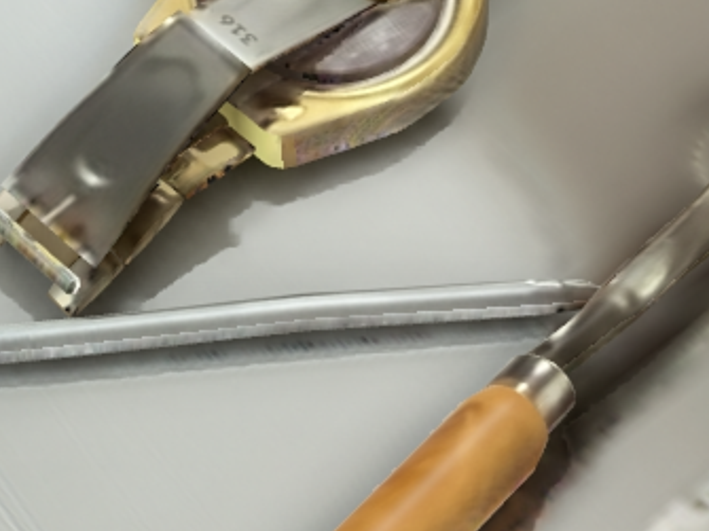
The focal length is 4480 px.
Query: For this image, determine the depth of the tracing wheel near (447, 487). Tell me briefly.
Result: It's roughly 0.557 m from the lens.
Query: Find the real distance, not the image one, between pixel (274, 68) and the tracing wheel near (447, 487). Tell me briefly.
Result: Straight line: 0.070 m.
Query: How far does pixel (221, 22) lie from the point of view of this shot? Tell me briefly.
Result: Roughly 0.592 m from the viewpoint.
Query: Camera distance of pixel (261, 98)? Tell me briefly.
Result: Roughly 0.594 m.
